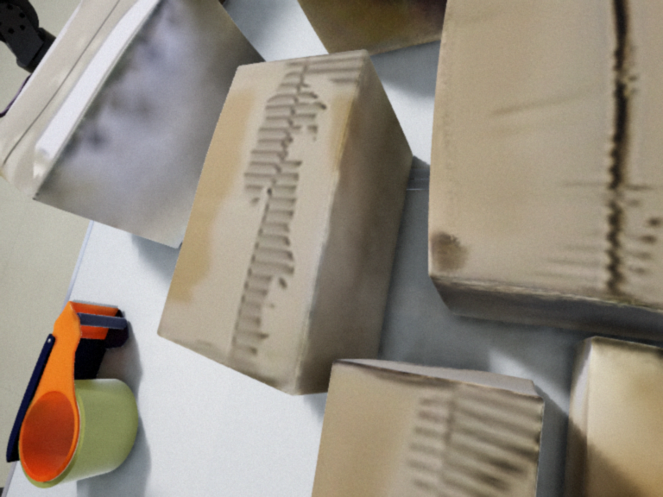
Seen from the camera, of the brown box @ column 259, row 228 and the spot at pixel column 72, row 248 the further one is the spot at pixel column 72, row 248.
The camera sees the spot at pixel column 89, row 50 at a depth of 0.332 m.
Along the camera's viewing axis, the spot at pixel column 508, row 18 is 0.227 m out.
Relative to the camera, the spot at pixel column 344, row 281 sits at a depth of 0.235 m.
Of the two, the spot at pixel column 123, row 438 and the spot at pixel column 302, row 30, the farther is the spot at pixel column 302, row 30.
